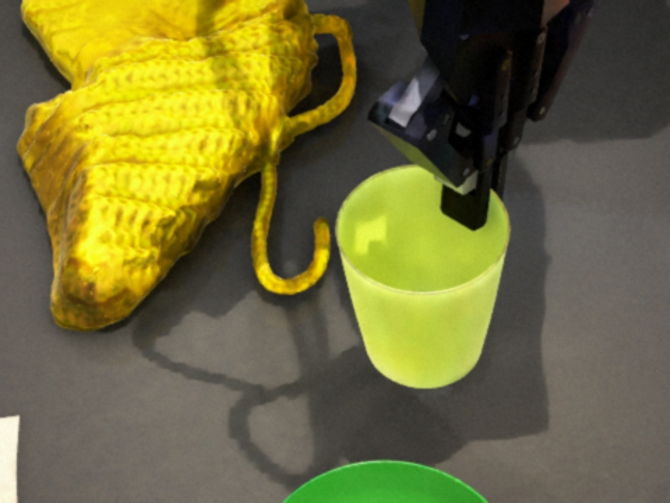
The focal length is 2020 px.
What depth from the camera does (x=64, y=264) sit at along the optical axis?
40.82 inches

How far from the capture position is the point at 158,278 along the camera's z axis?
3.446 feet

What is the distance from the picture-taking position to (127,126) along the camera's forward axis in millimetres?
1081

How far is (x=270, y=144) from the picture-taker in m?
1.101

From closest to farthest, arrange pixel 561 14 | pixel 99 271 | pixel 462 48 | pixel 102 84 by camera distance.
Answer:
pixel 462 48
pixel 561 14
pixel 99 271
pixel 102 84

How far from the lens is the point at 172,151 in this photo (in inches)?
42.31

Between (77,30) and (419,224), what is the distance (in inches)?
12.14

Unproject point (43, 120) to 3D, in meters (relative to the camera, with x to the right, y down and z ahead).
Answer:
(-0.161, -0.072, 1.112)

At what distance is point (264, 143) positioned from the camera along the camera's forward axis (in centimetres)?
110.0

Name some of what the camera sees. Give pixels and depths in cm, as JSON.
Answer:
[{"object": "yellow cup", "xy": [405, 313], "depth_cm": 87.9}, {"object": "yellow knitted cloth", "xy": [176, 116], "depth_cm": 108.7}]

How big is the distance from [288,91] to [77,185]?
141mm

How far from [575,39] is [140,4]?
0.358 meters

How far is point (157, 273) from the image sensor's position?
1.049 m

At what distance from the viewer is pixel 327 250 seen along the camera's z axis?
1.062 m

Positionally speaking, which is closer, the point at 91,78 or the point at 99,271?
the point at 99,271

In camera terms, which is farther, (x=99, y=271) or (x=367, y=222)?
(x=99, y=271)

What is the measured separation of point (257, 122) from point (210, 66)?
0.138 feet

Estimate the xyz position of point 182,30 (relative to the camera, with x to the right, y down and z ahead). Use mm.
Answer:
(-88, -127, 1160)
